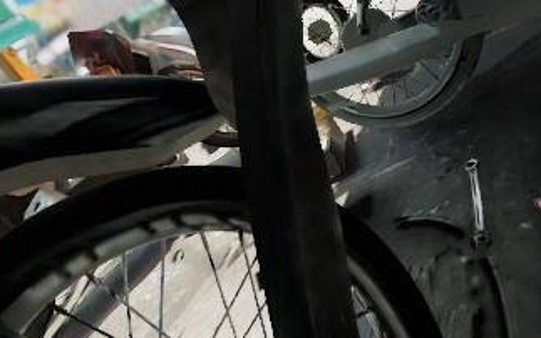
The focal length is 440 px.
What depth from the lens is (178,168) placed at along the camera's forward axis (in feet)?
1.44

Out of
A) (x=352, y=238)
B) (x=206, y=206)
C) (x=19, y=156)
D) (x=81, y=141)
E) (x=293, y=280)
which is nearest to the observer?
(x=293, y=280)

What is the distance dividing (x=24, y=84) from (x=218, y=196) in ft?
0.61

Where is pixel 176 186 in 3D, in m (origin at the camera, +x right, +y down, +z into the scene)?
(-0.086, 0.016, 0.420)

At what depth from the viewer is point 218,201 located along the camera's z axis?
0.43 meters

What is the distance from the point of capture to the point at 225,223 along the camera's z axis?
44.0 cm

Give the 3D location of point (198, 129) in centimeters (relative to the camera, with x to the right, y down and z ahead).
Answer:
(-7.1, -3.9, 44.5)

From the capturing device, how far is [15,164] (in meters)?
0.36

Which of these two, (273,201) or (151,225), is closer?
(273,201)

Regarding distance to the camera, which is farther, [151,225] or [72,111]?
[151,225]

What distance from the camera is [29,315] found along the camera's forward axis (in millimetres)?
359

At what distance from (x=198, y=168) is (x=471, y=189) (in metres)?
0.67

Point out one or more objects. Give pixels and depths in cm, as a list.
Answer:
- long silver wrench (479,225): 80.0 cm

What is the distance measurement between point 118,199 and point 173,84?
12.4cm

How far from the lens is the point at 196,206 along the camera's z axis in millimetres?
428

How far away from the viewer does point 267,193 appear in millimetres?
83

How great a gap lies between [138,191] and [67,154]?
0.07 metres

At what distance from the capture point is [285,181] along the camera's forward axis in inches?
3.41
